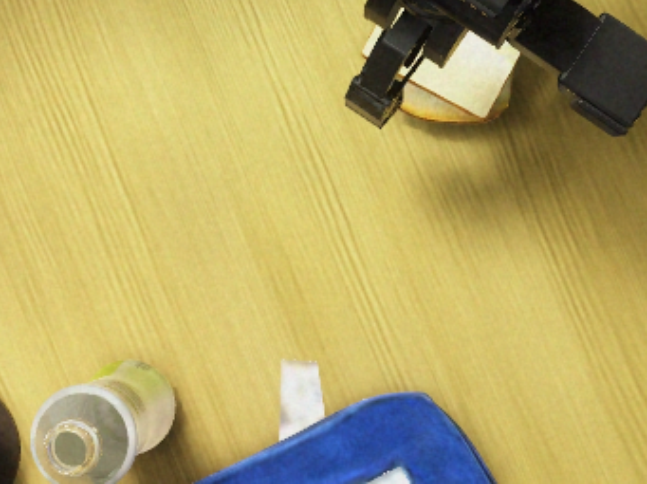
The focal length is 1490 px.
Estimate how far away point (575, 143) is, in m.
1.023
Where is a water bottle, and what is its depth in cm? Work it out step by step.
Position in the image: (107, 429)
Endpoints: (81, 385), (127, 470)
Span in the image = sqrt((127 - 81)^2 + (470 - 385)^2) = 97 px
True span ≈ 5.6 cm
Distance = focal length * true span / span in the image = 1490 * 5.6 / 97 = 86.0 cm
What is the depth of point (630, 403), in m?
1.010
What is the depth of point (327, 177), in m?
1.034
